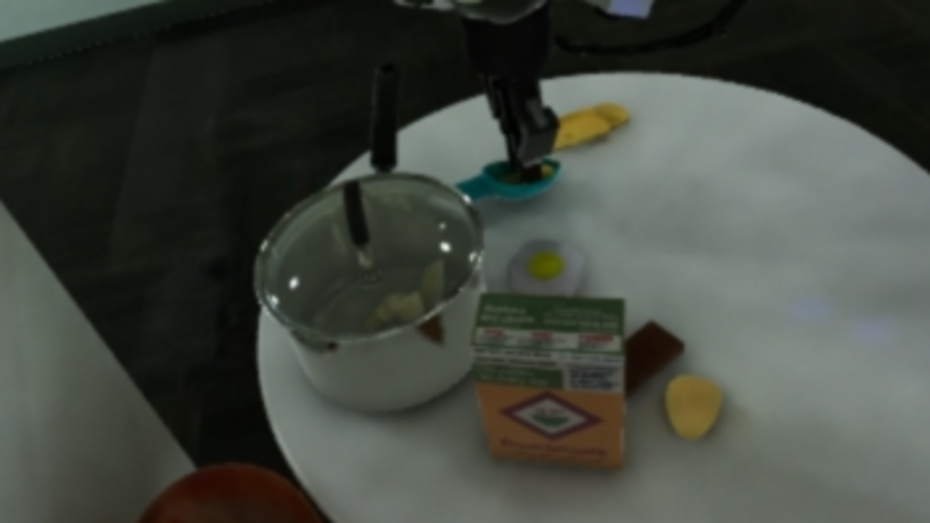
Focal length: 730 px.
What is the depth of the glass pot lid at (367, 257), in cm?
57.1
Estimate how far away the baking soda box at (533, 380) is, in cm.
43.4
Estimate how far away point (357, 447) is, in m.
0.54
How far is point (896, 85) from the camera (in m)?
1.88
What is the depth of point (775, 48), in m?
2.10
